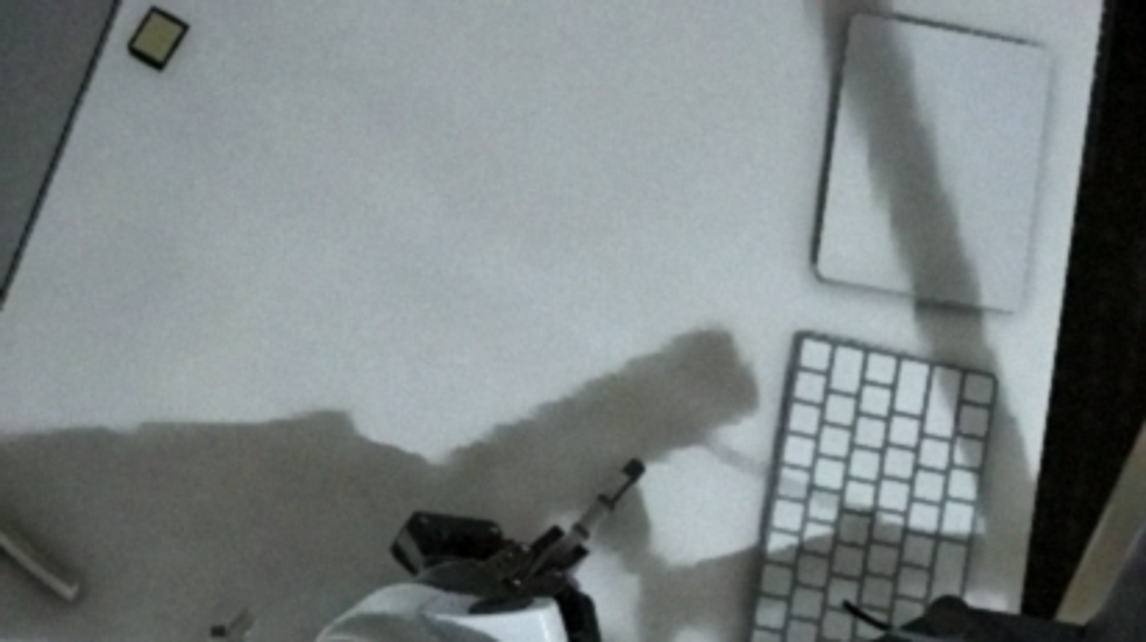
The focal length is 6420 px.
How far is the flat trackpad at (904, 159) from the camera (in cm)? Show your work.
Physical size: about 11.5 cm
Endpoints: (831, 150), (1035, 177)
Apparent size = sqrt((1035 - 831)^2 + (177 - 150)^2) = 206 px
Depth = focal length * physical size / apparent size = 6420 * 11.5 / 206 = 358.4 cm
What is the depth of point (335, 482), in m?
3.479
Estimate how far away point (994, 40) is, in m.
3.605
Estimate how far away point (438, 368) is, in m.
3.508
